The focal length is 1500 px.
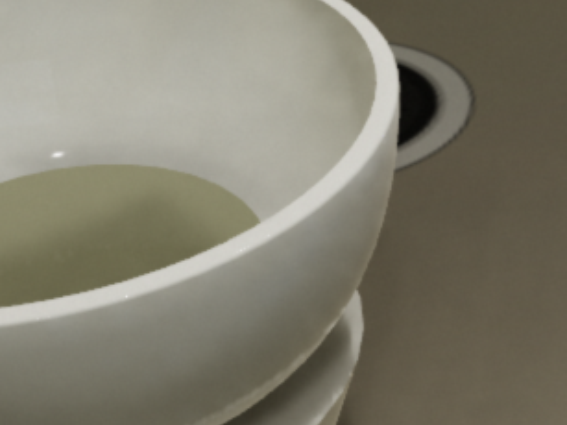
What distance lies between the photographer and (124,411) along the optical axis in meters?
0.282

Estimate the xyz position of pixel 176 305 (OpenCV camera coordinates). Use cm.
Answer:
(-1.9, 1.7, 27.0)

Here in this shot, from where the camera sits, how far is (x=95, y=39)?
0.405m

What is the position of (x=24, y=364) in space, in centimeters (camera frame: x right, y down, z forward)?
(-4.6, 2.7, 26.7)

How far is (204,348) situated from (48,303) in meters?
0.032

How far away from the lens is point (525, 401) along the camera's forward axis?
42.0 centimetres

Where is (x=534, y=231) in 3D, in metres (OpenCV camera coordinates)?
(0.082, 0.006, 0.491)

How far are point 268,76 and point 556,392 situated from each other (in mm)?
123

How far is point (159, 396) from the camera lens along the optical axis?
28.2 cm

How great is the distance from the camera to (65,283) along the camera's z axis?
0.350 m

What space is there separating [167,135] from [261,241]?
0.137 m

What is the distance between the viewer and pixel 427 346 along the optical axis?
17.56 inches

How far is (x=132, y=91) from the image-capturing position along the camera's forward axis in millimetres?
408

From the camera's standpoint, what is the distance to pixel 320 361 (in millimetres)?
348

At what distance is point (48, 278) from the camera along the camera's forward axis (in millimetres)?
353
